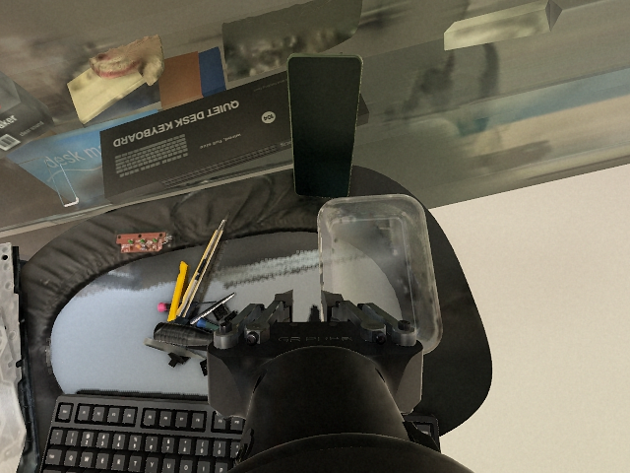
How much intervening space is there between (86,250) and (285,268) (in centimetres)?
28.3

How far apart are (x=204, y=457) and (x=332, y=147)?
363 millimetres

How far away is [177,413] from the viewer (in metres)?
0.300

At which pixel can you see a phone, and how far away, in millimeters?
(319,168), 335 millimeters

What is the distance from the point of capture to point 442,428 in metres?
0.291

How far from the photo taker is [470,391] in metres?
0.298

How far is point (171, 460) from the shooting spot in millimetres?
287

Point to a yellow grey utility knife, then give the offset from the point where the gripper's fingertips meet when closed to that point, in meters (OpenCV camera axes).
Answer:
[193,285], offset (-0.146, 0.013, 0.107)

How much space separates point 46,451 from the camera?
0.981 feet

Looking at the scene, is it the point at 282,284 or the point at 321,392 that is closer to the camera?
the point at 321,392

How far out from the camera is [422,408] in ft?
0.973

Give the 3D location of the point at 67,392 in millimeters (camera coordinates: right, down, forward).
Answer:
(-304, 190, 329)

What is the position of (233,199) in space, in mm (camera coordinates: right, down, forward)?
(-114, -52, 380)

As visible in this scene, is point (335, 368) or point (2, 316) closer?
point (335, 368)

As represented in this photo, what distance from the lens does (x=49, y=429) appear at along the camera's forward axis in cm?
31.4

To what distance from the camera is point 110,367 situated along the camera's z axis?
0.334 m

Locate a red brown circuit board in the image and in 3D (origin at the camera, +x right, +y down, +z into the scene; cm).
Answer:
[137,244], at (-24.2, 1.0, 36.7)

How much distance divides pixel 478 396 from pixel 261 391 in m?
0.309

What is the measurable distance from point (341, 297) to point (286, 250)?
0.176m

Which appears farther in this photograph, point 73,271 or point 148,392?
point 73,271

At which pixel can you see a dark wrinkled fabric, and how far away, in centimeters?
[62,273], 36.7 centimeters
